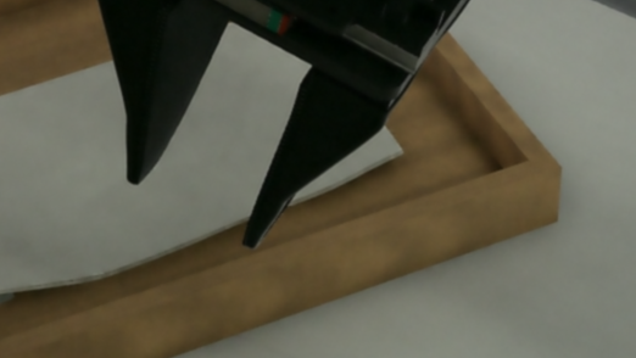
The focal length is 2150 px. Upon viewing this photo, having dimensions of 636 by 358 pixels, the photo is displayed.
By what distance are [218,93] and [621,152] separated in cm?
14.5

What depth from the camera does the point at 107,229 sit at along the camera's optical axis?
71.7cm

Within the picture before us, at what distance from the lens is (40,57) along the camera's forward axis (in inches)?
31.09

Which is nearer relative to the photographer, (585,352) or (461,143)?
(585,352)

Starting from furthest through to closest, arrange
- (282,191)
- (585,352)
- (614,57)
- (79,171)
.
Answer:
(614,57), (79,171), (585,352), (282,191)

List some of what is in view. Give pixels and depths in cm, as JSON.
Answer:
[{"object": "wooden tray", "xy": [453, 77], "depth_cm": 75.7}]

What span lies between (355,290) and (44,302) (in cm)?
10.1

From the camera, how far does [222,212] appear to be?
72.0cm

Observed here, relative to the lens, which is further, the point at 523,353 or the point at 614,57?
the point at 614,57

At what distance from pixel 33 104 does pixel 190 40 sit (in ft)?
0.700

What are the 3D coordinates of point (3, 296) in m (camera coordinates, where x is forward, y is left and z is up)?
(0.699, 0.102, -0.038)

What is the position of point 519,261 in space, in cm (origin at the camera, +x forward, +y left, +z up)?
(71.9, -6.7, -2.8)

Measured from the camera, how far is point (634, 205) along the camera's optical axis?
2.420 ft

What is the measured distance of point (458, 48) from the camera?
2.503ft

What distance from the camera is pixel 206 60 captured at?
0.587 meters

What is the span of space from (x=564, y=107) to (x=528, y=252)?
77mm

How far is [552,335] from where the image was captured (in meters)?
0.693

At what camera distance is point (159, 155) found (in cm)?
59.2
